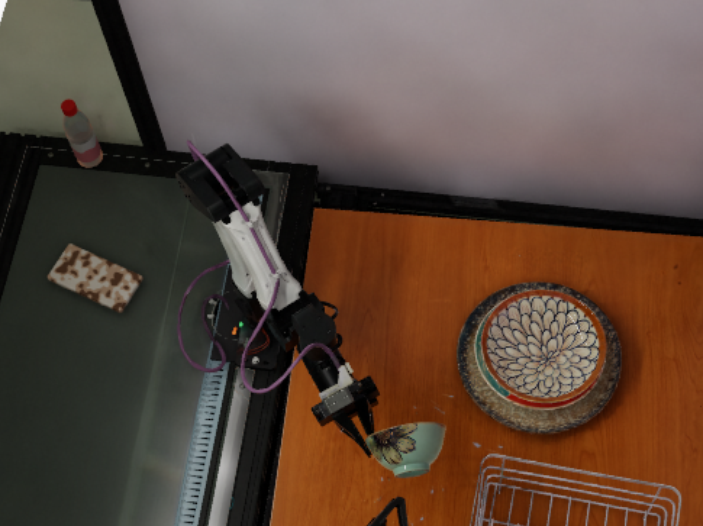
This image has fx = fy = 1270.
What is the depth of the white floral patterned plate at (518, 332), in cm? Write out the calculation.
Physical size ~ 20.5 cm
Opposite edges: (481, 346), (607, 346)
Size in pixels = 607 - 481 = 126 px
Depth = focal length * physical size / size in pixels = 1270 * 20.5 / 126 = 206.6 cm
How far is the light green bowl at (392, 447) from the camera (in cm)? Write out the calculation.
Physical size ~ 10.1 cm
Opposite edges: (374, 456), (442, 445)
Size in pixels = sqrt((442 - 374)**2 + (456 - 445)**2) = 69 px
Depth = focal length * physical size / size in pixels = 1270 * 10.1 / 69 = 185.9 cm
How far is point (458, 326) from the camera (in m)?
2.19
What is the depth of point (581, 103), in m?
2.04
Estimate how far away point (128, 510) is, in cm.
207.9
